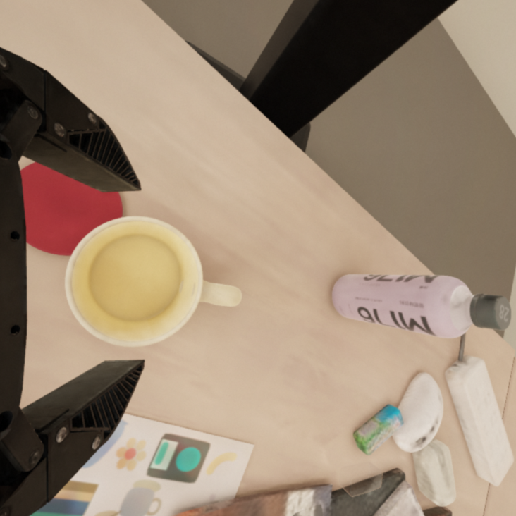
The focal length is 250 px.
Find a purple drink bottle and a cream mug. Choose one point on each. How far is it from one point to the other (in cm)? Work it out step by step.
Purple drink bottle: at (381, 296), depth: about 28.5 cm
Cream mug: at (118, 287), depth: about 24.5 cm
Difference across the image: about 27.8 cm
Depth difference = 28.5 - 24.5 = 4.0 cm
Straight-line distance = sqrt(difference across the image^2 + depth difference^2) = sqrt(27.8^2 + 4.0^2) = 28.1 cm
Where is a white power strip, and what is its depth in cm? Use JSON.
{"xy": [471, 375], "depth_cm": 45.0}
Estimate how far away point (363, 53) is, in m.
0.422
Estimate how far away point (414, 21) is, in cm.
36.2
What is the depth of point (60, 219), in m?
0.231
